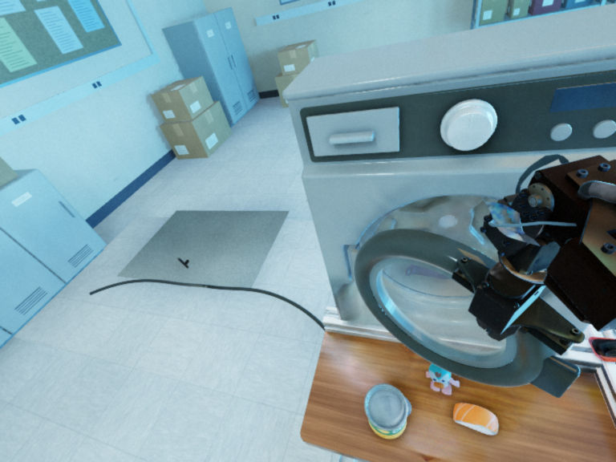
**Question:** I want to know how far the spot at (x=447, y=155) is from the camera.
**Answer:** 327mm

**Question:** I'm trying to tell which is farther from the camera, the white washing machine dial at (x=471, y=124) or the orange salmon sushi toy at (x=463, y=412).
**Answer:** the orange salmon sushi toy

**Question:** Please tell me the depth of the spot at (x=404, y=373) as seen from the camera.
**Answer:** 543mm

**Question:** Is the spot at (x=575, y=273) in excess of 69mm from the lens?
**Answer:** yes

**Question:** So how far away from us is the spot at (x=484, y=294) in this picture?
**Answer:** 215mm

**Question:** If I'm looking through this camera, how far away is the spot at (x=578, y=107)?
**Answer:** 264mm

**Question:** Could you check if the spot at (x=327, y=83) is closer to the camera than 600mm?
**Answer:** yes

